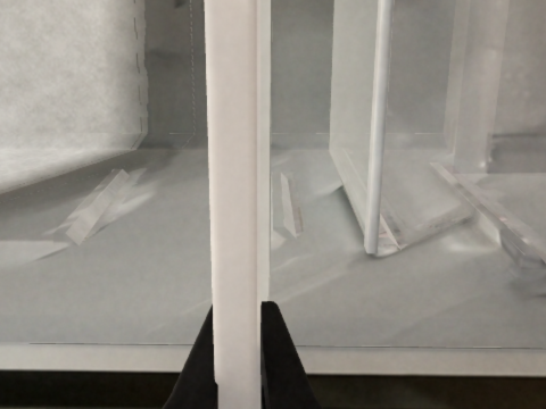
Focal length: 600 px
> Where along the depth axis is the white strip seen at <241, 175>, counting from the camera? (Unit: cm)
9.0
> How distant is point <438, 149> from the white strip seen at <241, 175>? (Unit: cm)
65.3
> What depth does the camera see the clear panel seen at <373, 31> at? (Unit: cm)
40.7
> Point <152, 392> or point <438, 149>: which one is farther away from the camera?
point <438, 149>
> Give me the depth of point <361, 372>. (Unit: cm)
32.6
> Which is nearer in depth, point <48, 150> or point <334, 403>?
point <334, 403>
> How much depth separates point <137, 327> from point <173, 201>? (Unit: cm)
19.7
